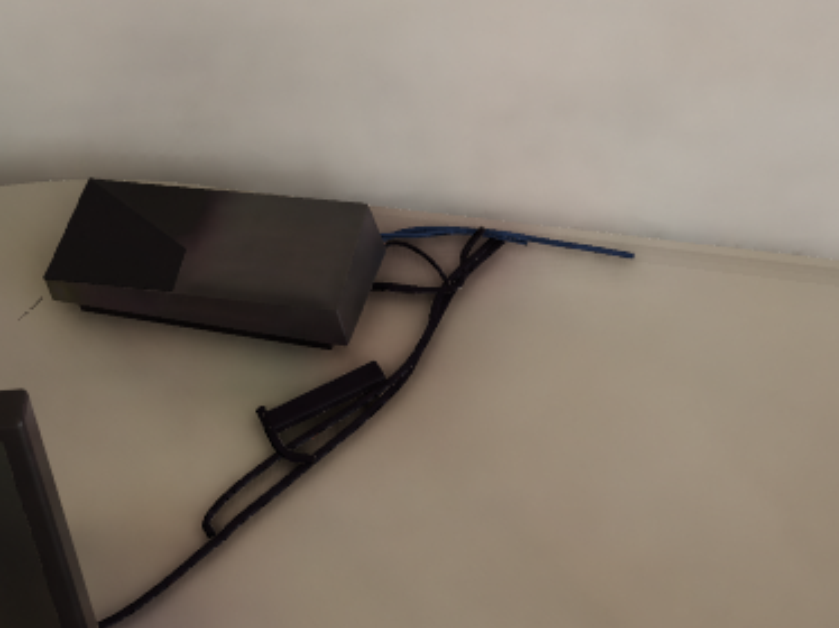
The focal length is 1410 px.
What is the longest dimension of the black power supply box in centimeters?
27.1 cm
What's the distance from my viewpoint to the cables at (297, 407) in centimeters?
111.0 cm
